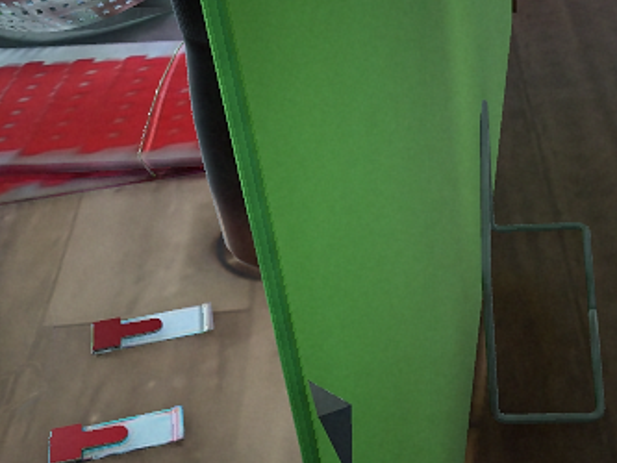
Prompt: Find the real distance, not the image one, between the wire stand at (595, 347) and the surface at (121, 371). A rough figure will do.
Response: Approx. 24 centimeters.

Prompt: Looking at this photo, is the surface at (338, 273) farther from the camera than the wire stand at (595, 347)? Reply YES or NO.
Response: NO.

Prompt: Taking 27 centimeters as the threshold, is the surface at (428, 310) beyond it from the camera? Reply YES or NO.
Response: YES.

Prompt: Compute the depth of the surface at (121, 371) in camera coordinates. A rough figure will do.
Response: Approx. 56 centimeters.

Prompt: quick q: the surface at (138, 386) under 30 centimeters from the cam? Reply YES or NO.
Response: NO.

Prompt: Quick one: the surface at (382, 408) or the surface at (75, 230), which is farther out from the camera?
Response: The surface at (75, 230).

Prompt: Range to the surface at (58, 306)? A rough figure will do.
Response: Approx. 61 centimeters.

Prompt: I'm wondering how far the surface at (382, 408) is from the surface at (58, 306). A rough figure will do.
Response: Approx. 37 centimeters.

